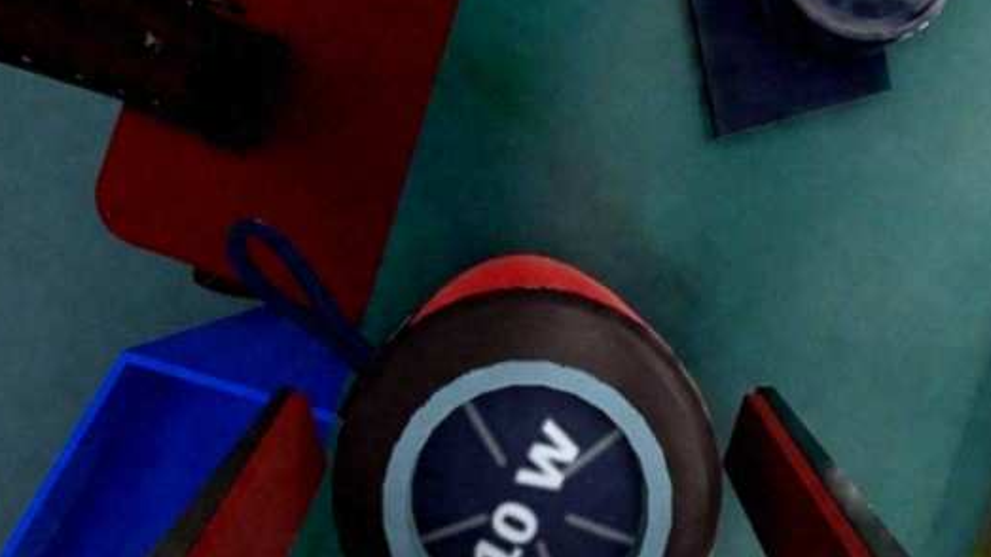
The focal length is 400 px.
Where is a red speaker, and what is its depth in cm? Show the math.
Location: (540, 455)
Edges: (331, 480), (672, 350)
Size in pixels = √((672 − 331)² + (480 − 350)²) = 365 px
Physical size ≈ 6.5 cm
Depth = focal length × physical size ÷ size in pixels = 400 × 6.5 ÷ 365 = 7.1 cm
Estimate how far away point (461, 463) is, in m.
0.071
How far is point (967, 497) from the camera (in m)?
0.159
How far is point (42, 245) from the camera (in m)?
0.910
